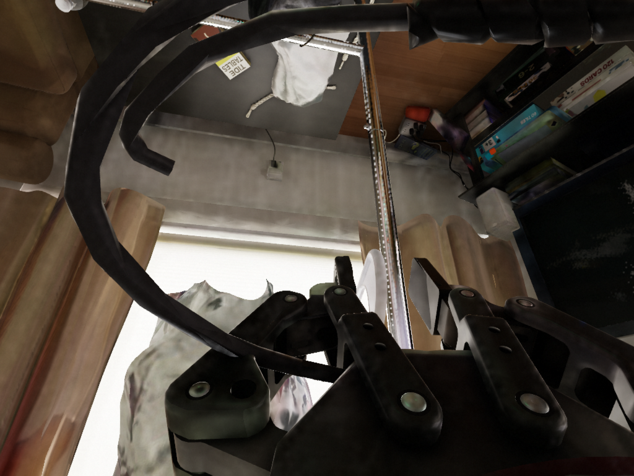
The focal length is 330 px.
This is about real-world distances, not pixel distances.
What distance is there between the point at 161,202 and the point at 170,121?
545 mm

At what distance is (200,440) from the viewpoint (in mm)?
73

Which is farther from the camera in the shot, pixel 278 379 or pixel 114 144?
pixel 114 144

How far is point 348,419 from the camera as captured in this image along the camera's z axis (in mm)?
72

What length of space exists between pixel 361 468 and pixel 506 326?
6.0 cm

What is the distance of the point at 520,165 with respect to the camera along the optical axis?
136.9 cm

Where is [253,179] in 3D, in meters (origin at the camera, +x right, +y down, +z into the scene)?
(-0.317, -0.293, 1.644)

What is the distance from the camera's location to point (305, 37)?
24.42 inches

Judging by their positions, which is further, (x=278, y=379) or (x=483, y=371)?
(x=278, y=379)

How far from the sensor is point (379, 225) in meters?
0.436

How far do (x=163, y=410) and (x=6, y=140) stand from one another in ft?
4.671

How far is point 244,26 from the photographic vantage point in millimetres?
73

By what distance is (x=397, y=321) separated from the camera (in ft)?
1.192

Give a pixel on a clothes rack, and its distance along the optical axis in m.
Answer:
(397, 328), 0.360 m

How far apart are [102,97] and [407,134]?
6.518 feet

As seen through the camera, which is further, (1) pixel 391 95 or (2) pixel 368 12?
(1) pixel 391 95

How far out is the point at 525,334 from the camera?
0.376 ft

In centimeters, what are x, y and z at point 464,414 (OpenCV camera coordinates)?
(3.3, 4.0, 7.4)
